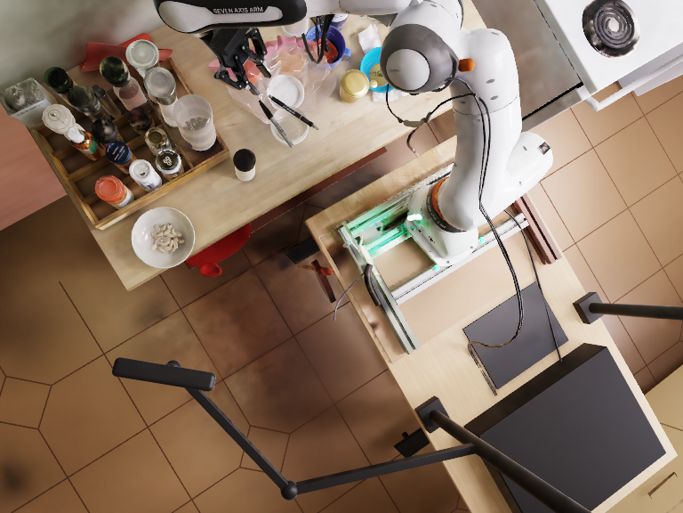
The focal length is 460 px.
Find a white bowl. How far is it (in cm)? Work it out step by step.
Position in the image: (140, 231)
Opposite edges: (140, 259), (184, 215)
Size in the image = √((184 − 140)² + (259 − 215)²) = 62 px
Actual size ≈ 14.5 cm
Depth = focal length × actual size ÷ size in the image = 460 × 14.5 ÷ 62 = 107.6 cm
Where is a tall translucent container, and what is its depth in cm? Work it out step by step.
Position in the image: (196, 137)
Opposite edges: (178, 129), (212, 115)
Size in the image = √((212 − 178)² + (129 − 115)²) = 37 px
Actual size ≈ 8.2 cm
Depth = focal length × actual size ÷ size in the image = 460 × 8.2 ÷ 37 = 101.9 cm
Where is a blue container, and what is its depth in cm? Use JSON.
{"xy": [341, 49], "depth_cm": 121.0}
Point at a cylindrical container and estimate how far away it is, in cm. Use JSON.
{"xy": [160, 82], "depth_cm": 96.4}
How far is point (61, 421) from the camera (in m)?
1.90
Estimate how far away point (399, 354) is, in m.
1.25
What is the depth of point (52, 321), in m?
1.91
